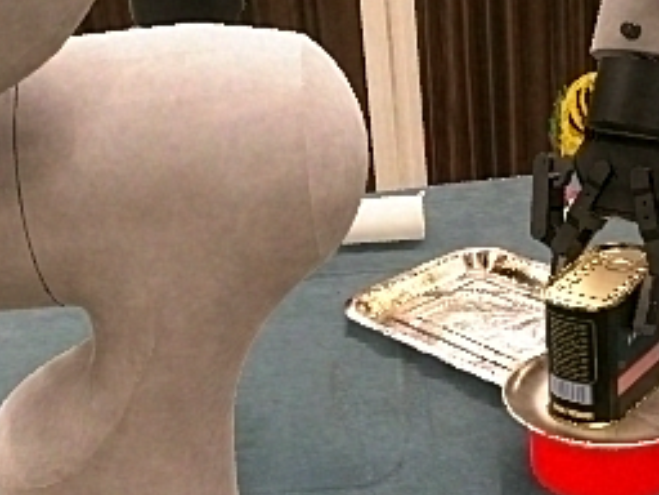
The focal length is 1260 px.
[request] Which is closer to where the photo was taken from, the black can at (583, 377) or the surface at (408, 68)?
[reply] That's the black can at (583, 377).
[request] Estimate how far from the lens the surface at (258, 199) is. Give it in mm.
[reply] I'd say 468 mm.
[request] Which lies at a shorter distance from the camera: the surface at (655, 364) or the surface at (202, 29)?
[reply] The surface at (202, 29) sits closer.
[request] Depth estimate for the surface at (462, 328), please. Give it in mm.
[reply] Depth: 1098 mm.
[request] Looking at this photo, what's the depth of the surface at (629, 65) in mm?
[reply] Maybe 813 mm.
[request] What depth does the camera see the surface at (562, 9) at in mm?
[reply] Close to 1748 mm.
